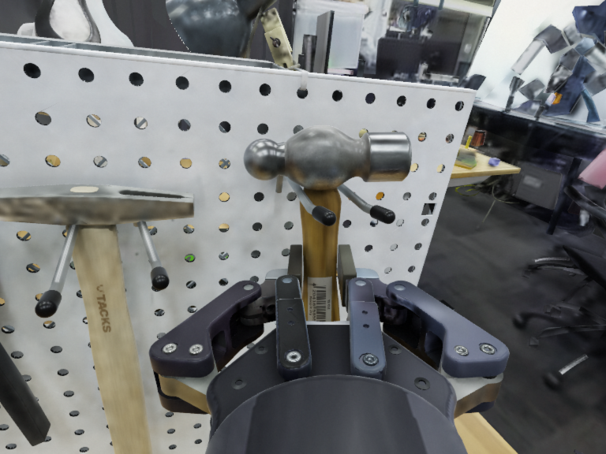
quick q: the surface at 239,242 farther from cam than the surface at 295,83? yes
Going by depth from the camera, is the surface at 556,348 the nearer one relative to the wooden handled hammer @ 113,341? no
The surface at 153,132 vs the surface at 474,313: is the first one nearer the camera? yes
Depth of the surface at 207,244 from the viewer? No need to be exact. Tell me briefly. 27 centimeters or so.
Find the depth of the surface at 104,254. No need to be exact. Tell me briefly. Estimated at 21 centimeters.
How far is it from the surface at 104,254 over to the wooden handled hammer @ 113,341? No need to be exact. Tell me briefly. I get 7 centimeters.
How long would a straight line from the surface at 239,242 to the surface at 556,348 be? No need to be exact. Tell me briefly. Estimated: 198 centimeters.
